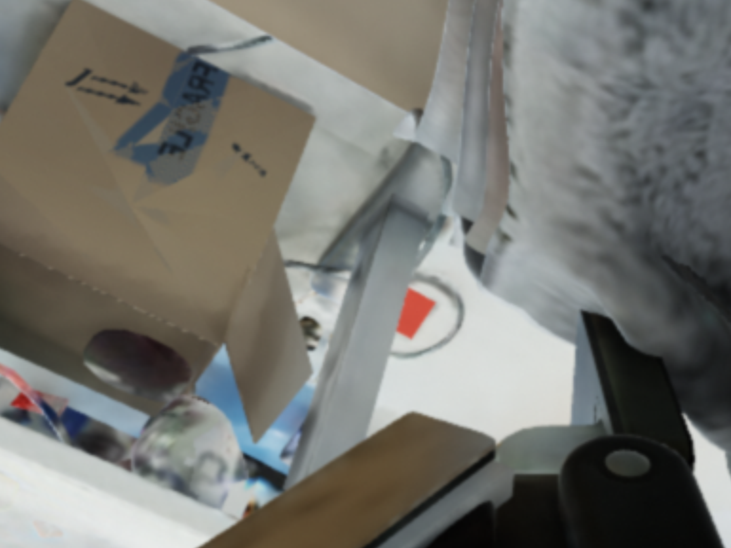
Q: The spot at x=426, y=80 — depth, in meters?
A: ~0.254 m.
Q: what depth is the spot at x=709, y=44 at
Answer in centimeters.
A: ~14.3 cm.
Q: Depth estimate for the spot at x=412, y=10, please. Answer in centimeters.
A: ~23.9 cm.
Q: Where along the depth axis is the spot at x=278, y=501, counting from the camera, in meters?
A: ~0.109 m.
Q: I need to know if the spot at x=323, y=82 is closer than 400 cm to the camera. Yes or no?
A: Yes.
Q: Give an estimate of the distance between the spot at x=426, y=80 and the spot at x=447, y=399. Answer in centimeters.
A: ~182.6 cm.
